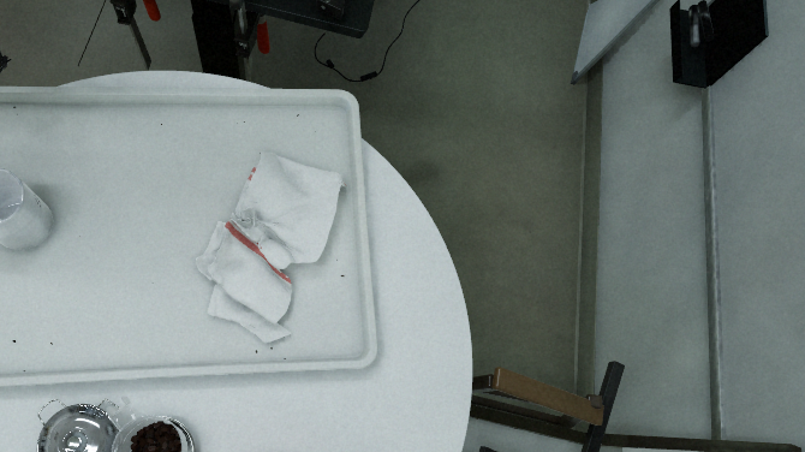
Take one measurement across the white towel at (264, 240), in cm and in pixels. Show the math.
True span: about 26.2 cm
Opposite edges: (234, 320), (295, 162)
Apparent span = sqrt((295 - 234)^2 + (320 - 162)^2) = 169 px
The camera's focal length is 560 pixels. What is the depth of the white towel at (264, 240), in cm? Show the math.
Depth = focal length * true span / apparent span = 560 * 26.2 / 169 = 86.8 cm
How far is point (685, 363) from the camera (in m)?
1.16
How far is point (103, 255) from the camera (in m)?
0.81
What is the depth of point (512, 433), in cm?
115.4
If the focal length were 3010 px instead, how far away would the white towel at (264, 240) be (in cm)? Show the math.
Depth = focal length * true span / apparent span = 3010 * 26.2 / 169 = 466.6 cm
